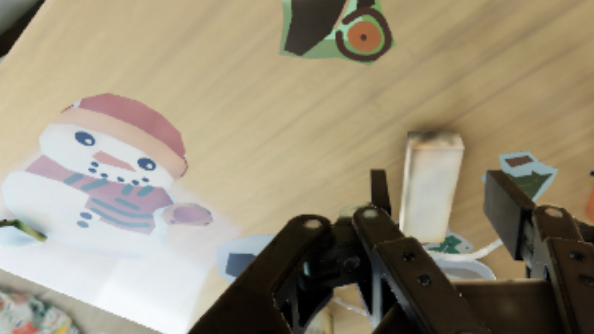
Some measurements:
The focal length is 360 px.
Which is nearer to us in this shot, the whitish block @ 421,195 or the flowered cushion @ 25,326? whitish block
need distance the flowered cushion @ 25,326 to the whitish block @ 421,195
Use inches. 49.2
Which has more distance from the camera: point 477,103 or point 17,123? point 17,123
Which of point 328,287 and point 275,318 is at the greater distance from the camera? point 328,287
Please report the distance between the lens and point 576,74. Use inches. 5.5
How far apart, point to point, are point 292,76 and point 275,318? Use inches. 4.4
Find the distance between point 292,76 and the camera. Use inches. 6.5
